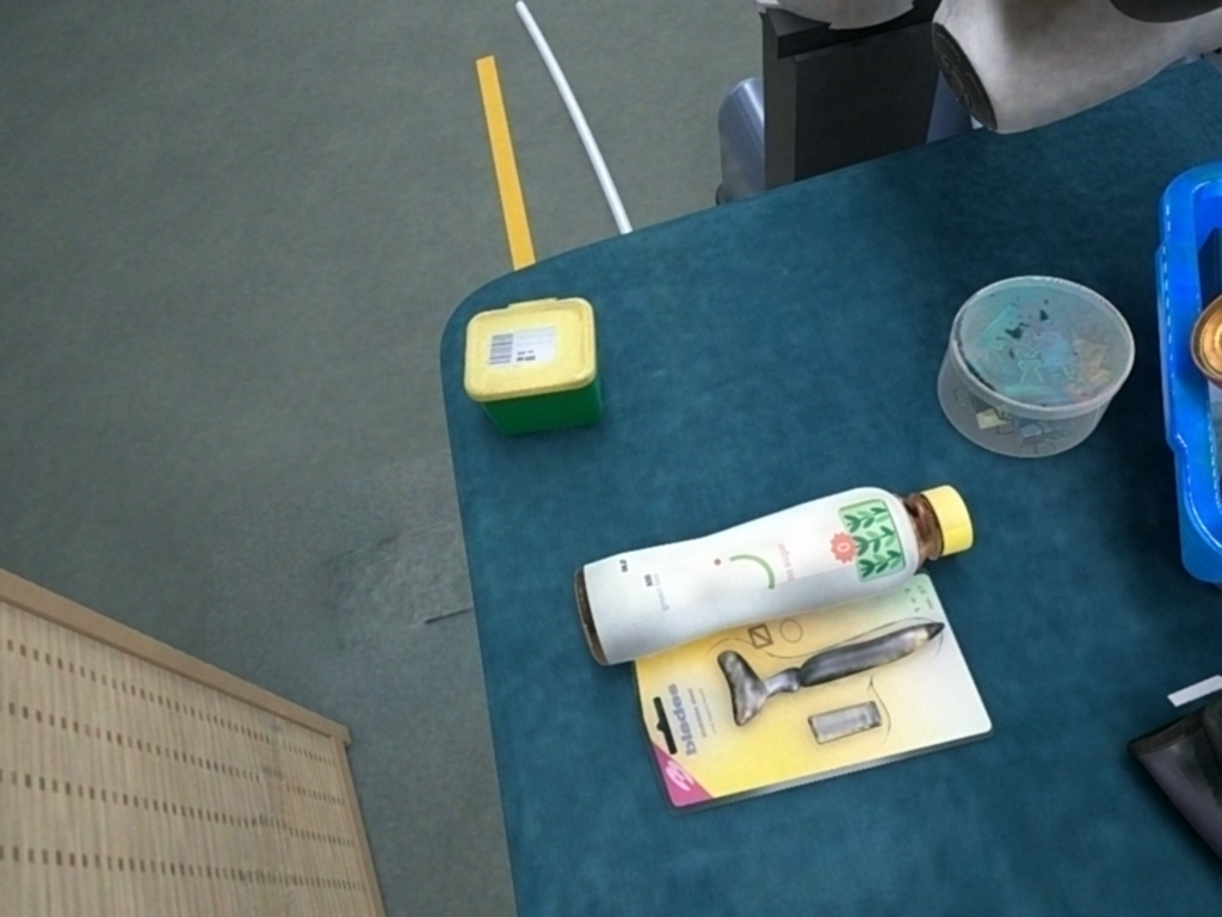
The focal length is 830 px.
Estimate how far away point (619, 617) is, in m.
0.47
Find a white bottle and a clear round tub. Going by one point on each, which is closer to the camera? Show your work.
White bottle: at (738, 561), depth ≈ 47.4 cm
Clear round tub: at (952, 395), depth ≈ 53.8 cm
Compare the depths: 47.4 < 53.8
Closer to the camera: white bottle
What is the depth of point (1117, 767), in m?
0.44
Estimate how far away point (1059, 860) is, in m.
0.43
